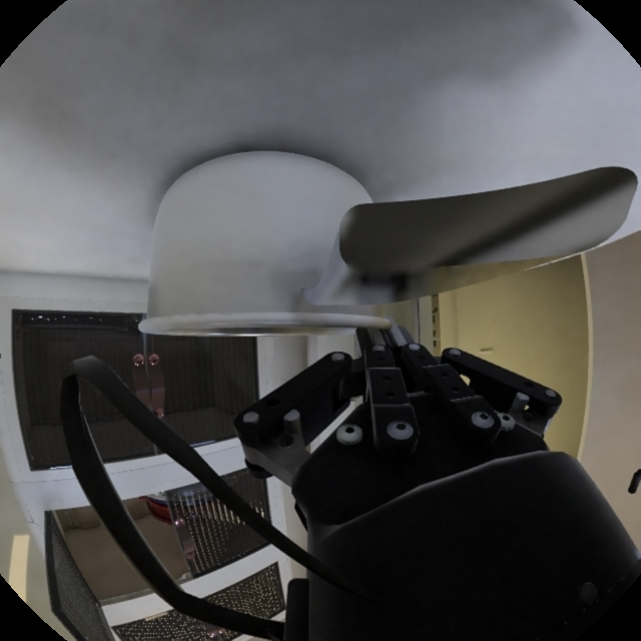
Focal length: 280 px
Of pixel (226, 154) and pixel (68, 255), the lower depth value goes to pixel (226, 154).
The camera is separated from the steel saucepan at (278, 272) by 10.0 centimeters.
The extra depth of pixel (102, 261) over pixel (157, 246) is 12.3 centimeters.
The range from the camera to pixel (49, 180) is 8.7 centimeters.
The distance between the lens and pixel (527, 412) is 8.7 centimeters.
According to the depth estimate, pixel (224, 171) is 10.1 centimeters from the camera.
